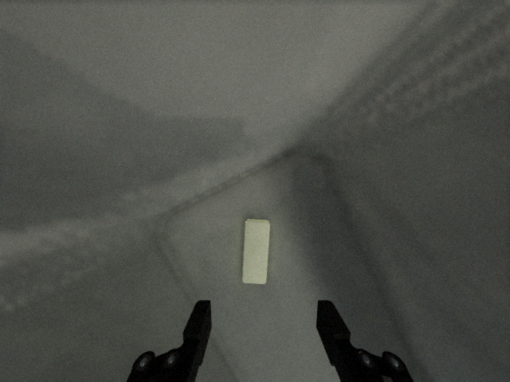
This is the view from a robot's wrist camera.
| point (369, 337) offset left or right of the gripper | Right 6 in |
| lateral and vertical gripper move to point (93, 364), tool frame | Left 4 in, down 2 in |
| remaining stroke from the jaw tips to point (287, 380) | 4 in |
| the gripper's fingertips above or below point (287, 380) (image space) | Above |
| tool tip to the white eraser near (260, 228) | 4 in |
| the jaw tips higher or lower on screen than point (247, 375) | Higher |
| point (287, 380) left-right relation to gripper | Right |
